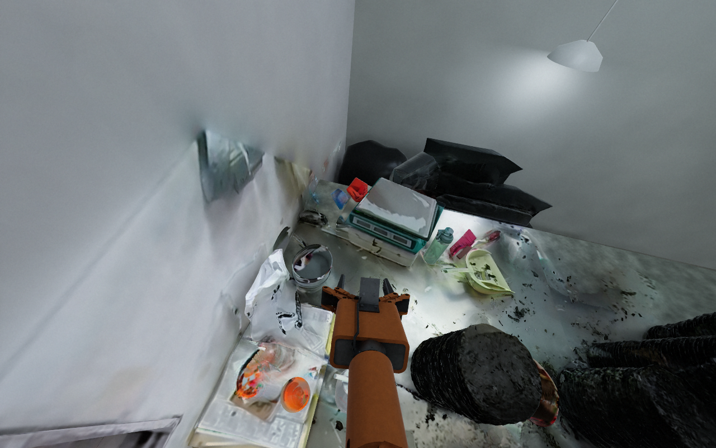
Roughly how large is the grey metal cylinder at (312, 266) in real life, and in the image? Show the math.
Physical size ≈ 19.5 cm
Opposite edges: (312, 244), (312, 292)
Size in the image = 292 - 244 = 48 px
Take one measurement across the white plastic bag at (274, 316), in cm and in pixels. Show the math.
Physical size ≈ 19.6 cm
Opposite edges: (250, 328), (301, 304)
Size in the image = √((301 - 250)² + (328 - 304)²) = 56 px
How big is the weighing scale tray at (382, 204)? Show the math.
Physical size ≈ 32.8 cm
Opposite edges: (368, 192), (436, 223)
Size in the image = √((436 - 368)² + (223 - 192)²) = 75 px
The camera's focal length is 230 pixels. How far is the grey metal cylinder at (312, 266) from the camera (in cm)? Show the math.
Distance from the camera = focal length · physical size / size in the image = 230 · 19.5 / 48 = 93.4 cm
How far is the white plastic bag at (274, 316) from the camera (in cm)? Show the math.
Distance from the camera = focal length · physical size / size in the image = 230 · 19.6 / 56 = 80.5 cm
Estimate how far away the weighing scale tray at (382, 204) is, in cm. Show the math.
Distance from the camera = focal length · physical size / size in the image = 230 · 32.8 / 75 = 100.6 cm
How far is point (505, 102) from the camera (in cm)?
150.6
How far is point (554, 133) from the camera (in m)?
1.58
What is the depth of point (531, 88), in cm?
141.8
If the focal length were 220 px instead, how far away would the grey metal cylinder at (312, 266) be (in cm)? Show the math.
Distance from the camera = focal length · physical size / size in the image = 220 · 19.5 / 48 = 89.4 cm
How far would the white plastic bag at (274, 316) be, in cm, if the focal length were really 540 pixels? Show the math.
Distance from the camera = focal length · physical size / size in the image = 540 · 19.6 / 56 = 189.0 cm
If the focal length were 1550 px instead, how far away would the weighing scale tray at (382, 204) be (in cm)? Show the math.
Distance from the camera = focal length · physical size / size in the image = 1550 · 32.8 / 75 = 677.9 cm
